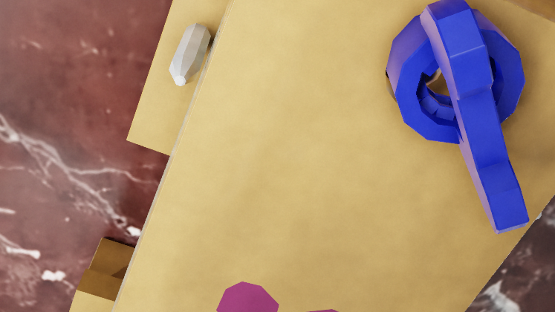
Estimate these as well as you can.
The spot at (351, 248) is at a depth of 14 cm.
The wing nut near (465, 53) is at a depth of 8 cm.
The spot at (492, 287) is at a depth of 24 cm.
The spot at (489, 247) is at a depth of 14 cm.
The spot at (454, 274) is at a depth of 14 cm.
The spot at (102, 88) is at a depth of 21 cm.
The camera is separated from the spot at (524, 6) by 11 cm.
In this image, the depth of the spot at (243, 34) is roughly 11 cm.
